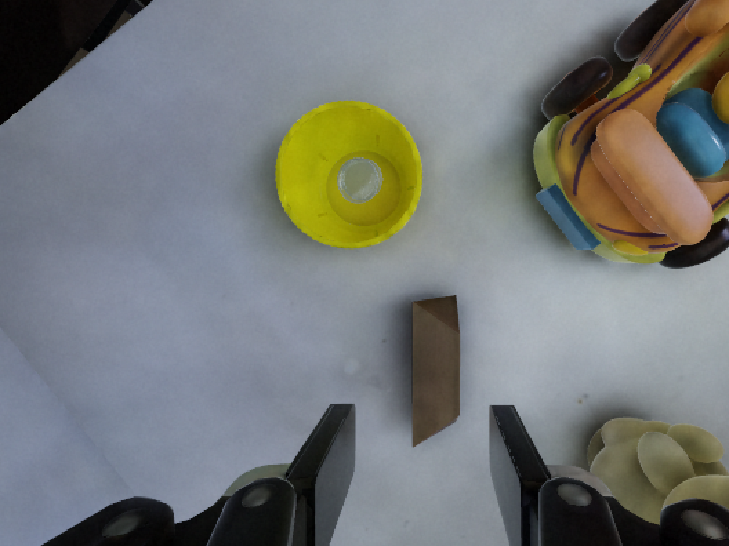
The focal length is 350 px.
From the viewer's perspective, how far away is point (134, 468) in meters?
0.21

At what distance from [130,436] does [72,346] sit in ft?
0.17

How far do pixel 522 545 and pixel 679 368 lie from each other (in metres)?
0.15

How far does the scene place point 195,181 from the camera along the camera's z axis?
189mm

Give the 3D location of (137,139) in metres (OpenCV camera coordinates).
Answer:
(-0.106, -0.066, 0.193)

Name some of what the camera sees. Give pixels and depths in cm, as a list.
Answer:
- flat clear glass drop (362,186): 15.6 cm
- yellow cup (398,157): 16.4 cm

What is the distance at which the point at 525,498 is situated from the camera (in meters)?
0.07

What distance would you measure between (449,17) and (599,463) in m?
0.22

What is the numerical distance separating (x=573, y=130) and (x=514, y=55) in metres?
0.07

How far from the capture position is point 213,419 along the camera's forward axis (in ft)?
0.65

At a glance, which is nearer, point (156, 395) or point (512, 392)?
point (512, 392)

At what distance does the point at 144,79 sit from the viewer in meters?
0.19

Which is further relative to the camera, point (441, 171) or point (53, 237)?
point (53, 237)

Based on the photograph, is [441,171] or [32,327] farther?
[32,327]

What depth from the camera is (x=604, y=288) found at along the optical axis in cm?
15.3

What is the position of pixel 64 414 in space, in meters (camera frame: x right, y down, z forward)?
(-0.143, 0.069, 0.209)

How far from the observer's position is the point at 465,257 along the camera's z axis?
16.6 cm

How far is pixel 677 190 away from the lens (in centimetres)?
9.1
